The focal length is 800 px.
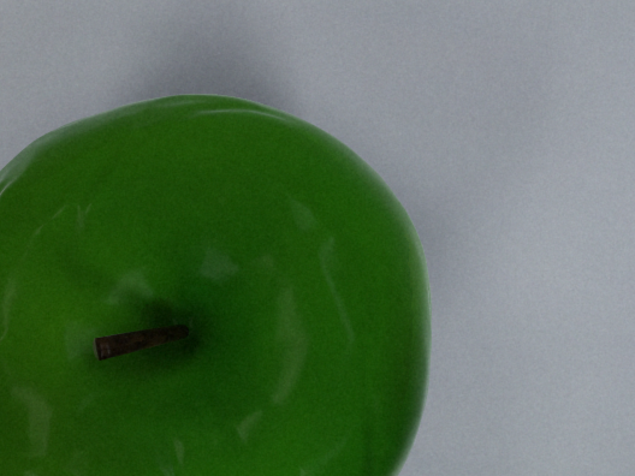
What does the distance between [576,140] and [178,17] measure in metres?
0.09

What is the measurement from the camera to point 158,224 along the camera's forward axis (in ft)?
0.35

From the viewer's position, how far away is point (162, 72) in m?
0.16

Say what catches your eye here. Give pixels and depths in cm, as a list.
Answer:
- green apple (108,328): 10.7 cm

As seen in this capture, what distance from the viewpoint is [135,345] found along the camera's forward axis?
10.0 cm

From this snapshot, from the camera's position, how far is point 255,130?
4.38 inches

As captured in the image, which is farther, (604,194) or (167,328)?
(604,194)

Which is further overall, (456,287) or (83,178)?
(456,287)

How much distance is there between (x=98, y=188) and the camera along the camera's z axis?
10.5 centimetres

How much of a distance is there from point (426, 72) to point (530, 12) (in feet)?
0.08

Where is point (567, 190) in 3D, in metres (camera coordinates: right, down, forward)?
(0.055, -0.010, 0.178)

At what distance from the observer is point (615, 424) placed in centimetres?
20.6

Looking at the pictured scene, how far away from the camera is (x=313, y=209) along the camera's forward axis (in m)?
0.11

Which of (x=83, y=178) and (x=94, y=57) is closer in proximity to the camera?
(x=83, y=178)

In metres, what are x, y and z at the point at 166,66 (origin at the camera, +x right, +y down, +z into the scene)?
(-0.031, -0.035, 0.160)

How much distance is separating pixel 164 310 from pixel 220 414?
0.057 feet

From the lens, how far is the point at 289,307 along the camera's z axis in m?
0.11
